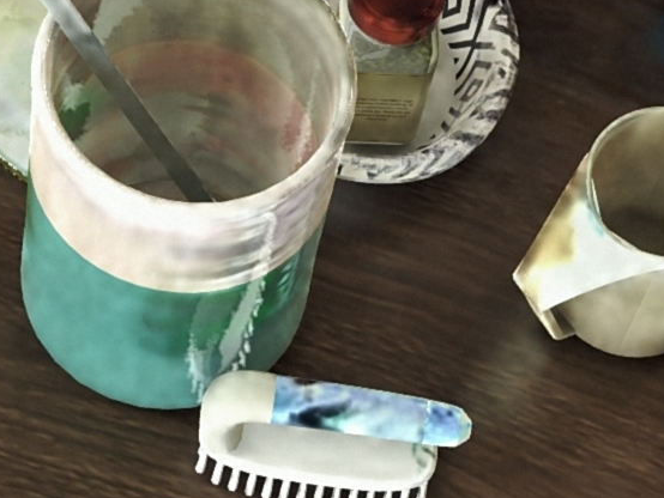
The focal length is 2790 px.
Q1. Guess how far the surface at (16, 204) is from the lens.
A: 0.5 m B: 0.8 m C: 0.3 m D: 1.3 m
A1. D

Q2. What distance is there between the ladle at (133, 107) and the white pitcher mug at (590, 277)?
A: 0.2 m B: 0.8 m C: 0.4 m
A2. A

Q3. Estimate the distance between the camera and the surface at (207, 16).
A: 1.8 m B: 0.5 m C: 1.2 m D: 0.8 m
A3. C

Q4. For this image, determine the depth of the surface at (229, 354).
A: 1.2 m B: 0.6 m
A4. A

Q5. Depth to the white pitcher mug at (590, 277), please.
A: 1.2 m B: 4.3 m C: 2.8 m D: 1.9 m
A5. A

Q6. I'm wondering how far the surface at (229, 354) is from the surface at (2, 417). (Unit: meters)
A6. 0.1 m

